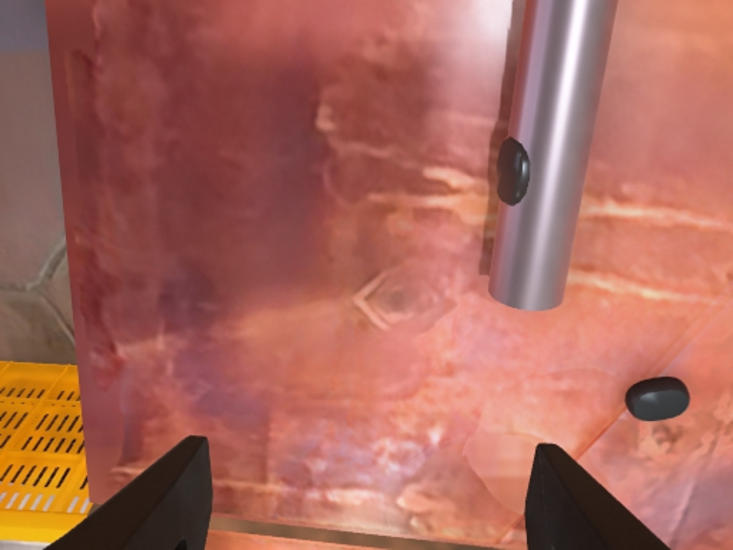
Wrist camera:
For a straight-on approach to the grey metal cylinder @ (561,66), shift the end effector 44 millimeters to the right and 38 millimeters up.
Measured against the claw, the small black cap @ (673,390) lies right.
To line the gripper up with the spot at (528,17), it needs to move 36 millimeters to the right.
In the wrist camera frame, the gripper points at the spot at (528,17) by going up.
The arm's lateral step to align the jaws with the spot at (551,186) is 45 millimeters to the right.
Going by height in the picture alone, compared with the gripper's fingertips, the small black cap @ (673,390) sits higher.
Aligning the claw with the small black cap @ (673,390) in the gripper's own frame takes 97 millimeters to the right and 70 millimeters down.
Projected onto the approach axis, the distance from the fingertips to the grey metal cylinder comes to 103 millimeters.
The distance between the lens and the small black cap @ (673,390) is 240 millimeters.
